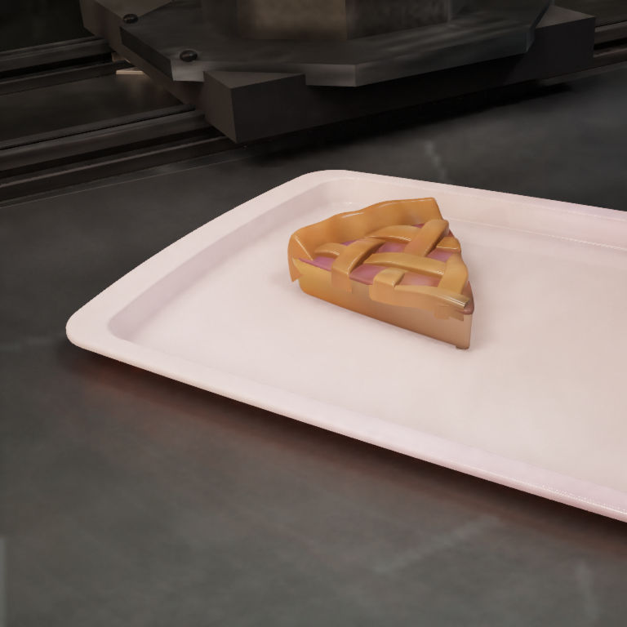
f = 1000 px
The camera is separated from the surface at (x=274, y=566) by 22 centimetres.
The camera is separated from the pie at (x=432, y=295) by 28 centimetres.
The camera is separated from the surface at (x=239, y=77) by 42 centimetres.
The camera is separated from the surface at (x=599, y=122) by 45 centimetres.
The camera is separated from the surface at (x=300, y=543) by 22 centimetres.
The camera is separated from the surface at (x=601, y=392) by 26 centimetres.
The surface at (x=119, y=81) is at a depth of 58 centimetres.
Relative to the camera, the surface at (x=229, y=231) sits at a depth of 35 centimetres.
